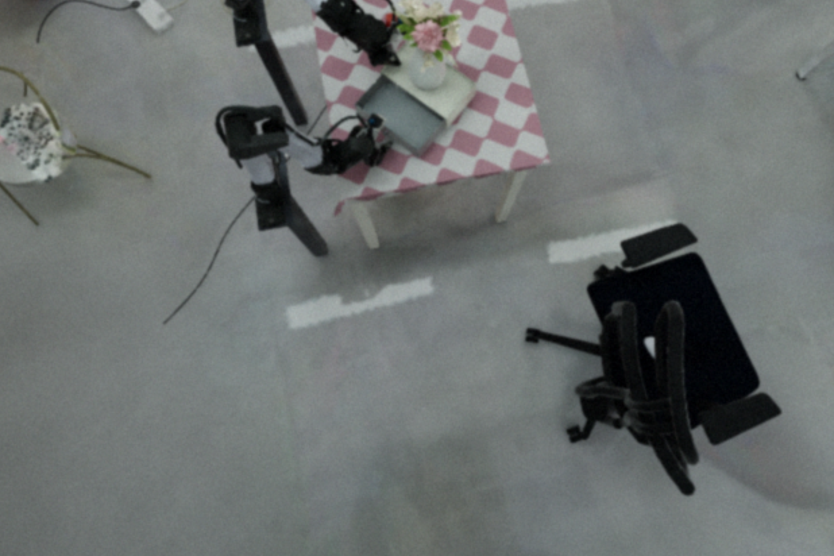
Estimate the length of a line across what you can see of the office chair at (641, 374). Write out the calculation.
Physical size ≈ 55.4 cm
Endpoints: (581, 405), (735, 329)
Apparent size = √((735 − 581)² + (405 − 329)²) = 172 px
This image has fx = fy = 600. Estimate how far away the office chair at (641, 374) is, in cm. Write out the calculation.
Depth = focal length × physical size / apparent size = 600 × 55.4 / 172 = 193.3 cm
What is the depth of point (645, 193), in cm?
259.0
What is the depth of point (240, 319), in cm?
232.6
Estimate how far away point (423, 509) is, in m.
2.18
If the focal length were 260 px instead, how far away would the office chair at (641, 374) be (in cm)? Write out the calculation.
Depth = focal length × physical size / apparent size = 260 × 55.4 / 172 = 83.7 cm
